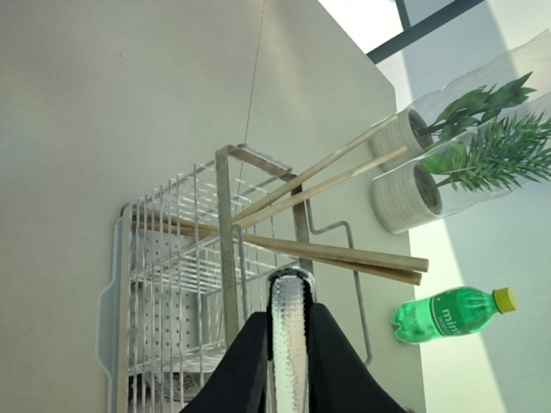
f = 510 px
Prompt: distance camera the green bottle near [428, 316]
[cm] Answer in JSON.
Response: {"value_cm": 69.6}

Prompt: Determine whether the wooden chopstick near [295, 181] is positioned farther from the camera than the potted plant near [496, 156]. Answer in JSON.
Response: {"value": false}

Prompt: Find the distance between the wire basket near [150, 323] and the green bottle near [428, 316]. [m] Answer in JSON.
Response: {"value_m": 0.427}

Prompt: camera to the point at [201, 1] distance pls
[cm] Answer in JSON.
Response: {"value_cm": 66.2}

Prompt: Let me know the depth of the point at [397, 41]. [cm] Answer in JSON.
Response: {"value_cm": 149.6}

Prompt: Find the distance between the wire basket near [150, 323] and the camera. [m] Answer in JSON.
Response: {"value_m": 0.404}

